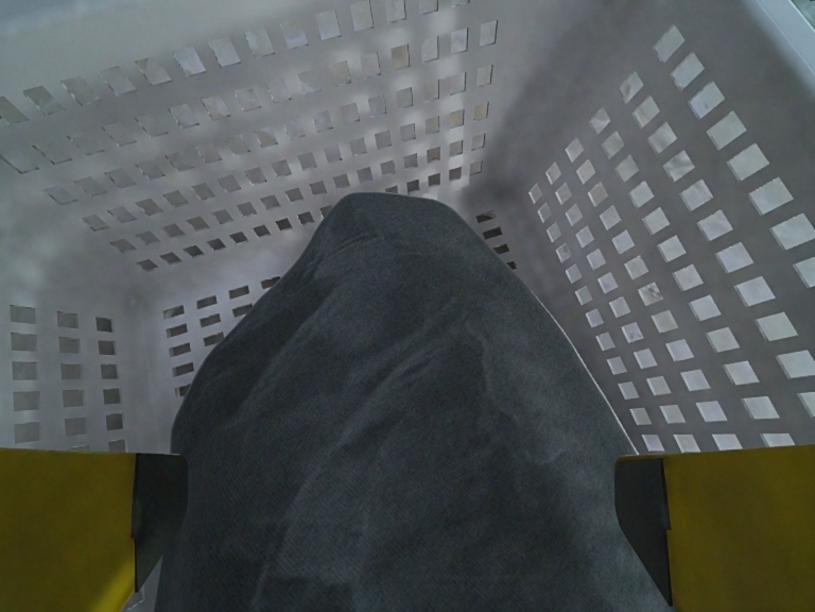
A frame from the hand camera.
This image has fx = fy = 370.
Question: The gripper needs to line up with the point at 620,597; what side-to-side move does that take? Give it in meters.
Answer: right by 0.058 metres

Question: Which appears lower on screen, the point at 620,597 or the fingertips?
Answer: the point at 620,597

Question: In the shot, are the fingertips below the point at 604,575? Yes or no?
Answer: no

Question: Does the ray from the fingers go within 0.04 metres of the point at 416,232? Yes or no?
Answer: no

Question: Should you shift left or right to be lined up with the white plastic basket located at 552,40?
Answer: right

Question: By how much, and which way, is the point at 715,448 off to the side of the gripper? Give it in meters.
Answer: right by 0.102 metres

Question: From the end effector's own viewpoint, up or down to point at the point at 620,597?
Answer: down

